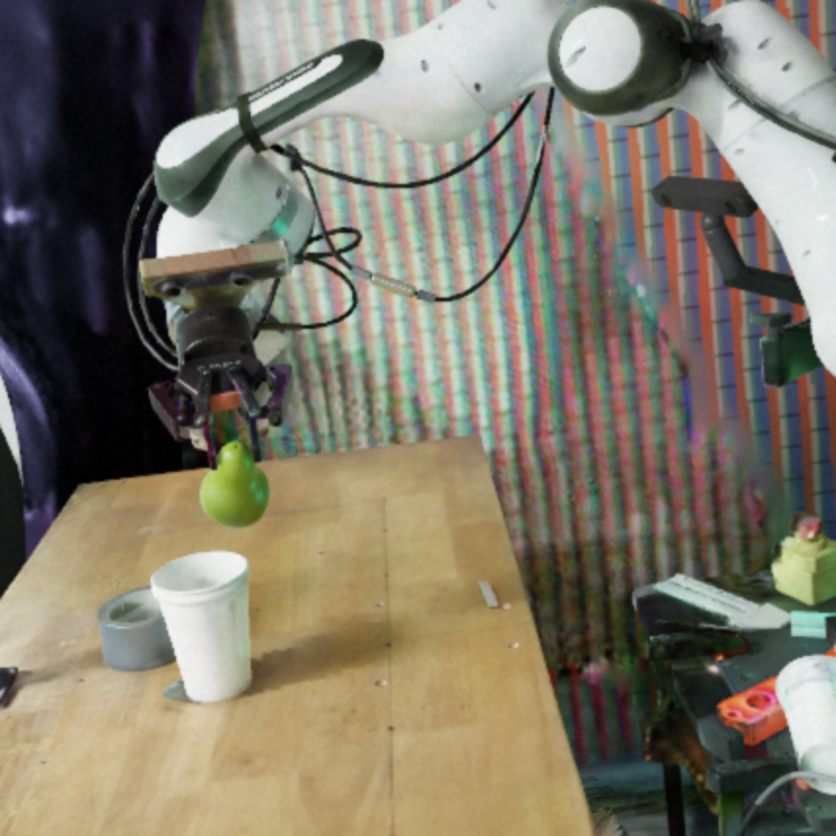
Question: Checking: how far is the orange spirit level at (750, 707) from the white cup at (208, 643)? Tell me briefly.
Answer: About 49.4 centimetres apart.

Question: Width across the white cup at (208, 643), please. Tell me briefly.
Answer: 7.2 centimetres, roughly.

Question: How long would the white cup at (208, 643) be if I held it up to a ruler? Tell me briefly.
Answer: I'd put the white cup at (208, 643) at 13.6 centimetres.

